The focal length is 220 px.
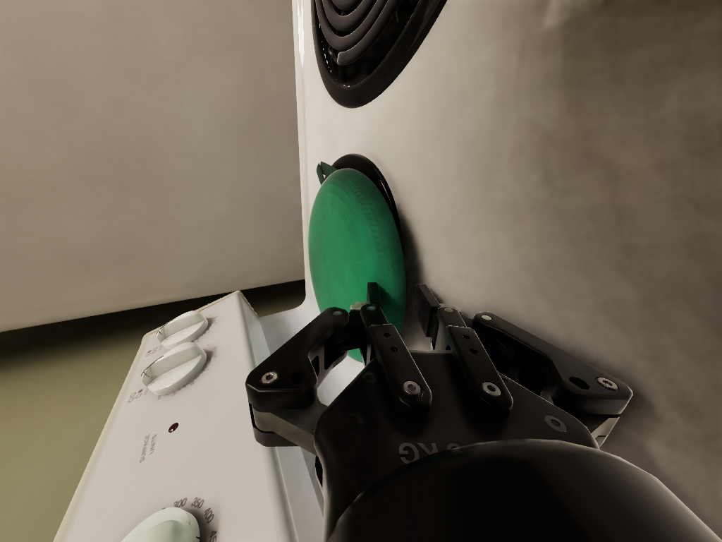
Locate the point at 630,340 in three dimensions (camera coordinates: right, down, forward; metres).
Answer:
(0.101, 0.026, 0.084)

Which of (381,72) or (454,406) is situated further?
(381,72)

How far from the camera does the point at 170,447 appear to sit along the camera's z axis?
0.171m

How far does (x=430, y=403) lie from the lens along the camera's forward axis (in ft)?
0.216

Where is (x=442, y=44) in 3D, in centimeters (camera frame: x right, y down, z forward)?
(4.7, -13.1, 13.0)

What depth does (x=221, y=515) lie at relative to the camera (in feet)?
0.422

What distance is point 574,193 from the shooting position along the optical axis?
91 millimetres

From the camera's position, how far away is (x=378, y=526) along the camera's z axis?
0.115 feet

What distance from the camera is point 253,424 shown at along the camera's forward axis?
0.261 feet

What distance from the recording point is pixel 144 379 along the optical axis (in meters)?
0.216

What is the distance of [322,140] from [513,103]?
232 mm

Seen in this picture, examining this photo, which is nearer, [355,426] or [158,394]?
[355,426]

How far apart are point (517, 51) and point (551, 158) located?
52 millimetres

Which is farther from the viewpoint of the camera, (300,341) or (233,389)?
(233,389)

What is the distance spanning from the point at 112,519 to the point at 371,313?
211 millimetres

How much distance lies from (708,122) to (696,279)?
4.6 cm

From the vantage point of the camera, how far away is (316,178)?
31.7 cm
